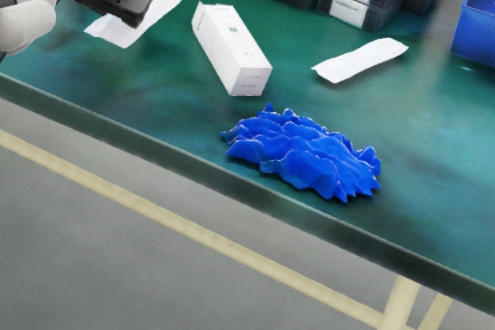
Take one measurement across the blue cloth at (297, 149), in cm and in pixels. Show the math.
Actual size ≈ 17.8 cm
Edge pixels: (238, 122), (379, 187)
Size in pixels = √((379 - 238)² + (187 - 122)²) = 155 px
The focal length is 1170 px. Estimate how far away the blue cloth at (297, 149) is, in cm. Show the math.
Depth = focal length · actual size / size in pixels = 1170 · 17.8 / 155 = 134.4 cm
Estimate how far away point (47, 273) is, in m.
2.26
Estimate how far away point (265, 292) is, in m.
2.32
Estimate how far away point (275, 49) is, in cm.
159.3
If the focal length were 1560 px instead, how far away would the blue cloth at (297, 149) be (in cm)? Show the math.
Depth = focal length · actual size / size in pixels = 1560 · 17.8 / 155 = 179.1 cm
